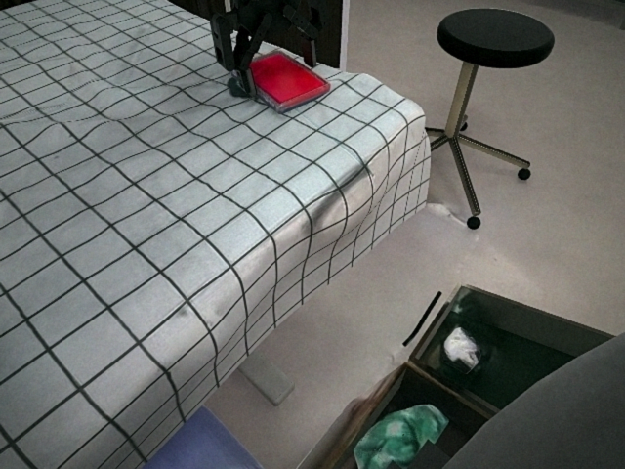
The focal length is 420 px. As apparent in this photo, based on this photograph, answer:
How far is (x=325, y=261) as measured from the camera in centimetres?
50.6

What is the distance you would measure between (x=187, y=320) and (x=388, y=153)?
0.293 metres

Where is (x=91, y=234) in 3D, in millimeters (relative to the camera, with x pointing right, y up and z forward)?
(-202, 0, 386)

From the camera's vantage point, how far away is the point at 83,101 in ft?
1.786

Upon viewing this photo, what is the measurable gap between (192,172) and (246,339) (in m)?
0.187

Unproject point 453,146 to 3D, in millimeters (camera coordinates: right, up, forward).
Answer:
(475, 298, 1425)

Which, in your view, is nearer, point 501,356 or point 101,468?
point 101,468

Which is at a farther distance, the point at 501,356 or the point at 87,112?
the point at 501,356

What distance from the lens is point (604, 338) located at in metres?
0.849

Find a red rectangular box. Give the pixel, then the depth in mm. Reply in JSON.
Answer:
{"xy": [276, 86], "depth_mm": 538}

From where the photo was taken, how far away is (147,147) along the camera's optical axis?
476mm

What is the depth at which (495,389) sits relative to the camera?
0.875 m

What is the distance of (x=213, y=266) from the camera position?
1.191ft

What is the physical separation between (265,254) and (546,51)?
120.0 centimetres

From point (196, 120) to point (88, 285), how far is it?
9.64 inches

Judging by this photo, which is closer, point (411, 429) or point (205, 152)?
point (205, 152)

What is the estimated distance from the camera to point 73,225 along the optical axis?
0.393 meters

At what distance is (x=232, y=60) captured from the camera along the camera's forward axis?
0.485 metres

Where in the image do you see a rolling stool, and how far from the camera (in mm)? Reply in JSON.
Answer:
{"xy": [523, 39], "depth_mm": 1222}
